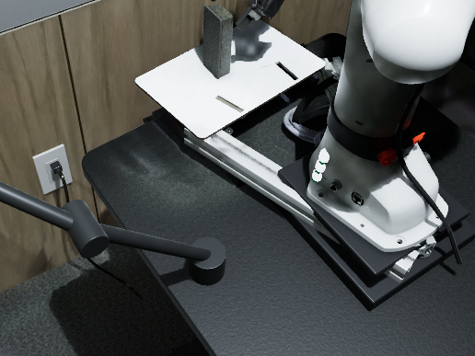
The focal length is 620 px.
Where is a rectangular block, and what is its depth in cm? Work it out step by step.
Position in the image: (221, 28)
Opposite edges: (216, 78), (218, 3)
Apparent size = √((218 − 216)² + (78 − 3)²) = 75 px
Actual size ≈ 13.4 cm
Depth = focal length × actual size / apparent size = 620 × 13.4 / 75 = 110.8 cm
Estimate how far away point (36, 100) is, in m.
1.438
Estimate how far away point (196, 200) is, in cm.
103.1
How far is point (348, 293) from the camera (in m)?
0.928
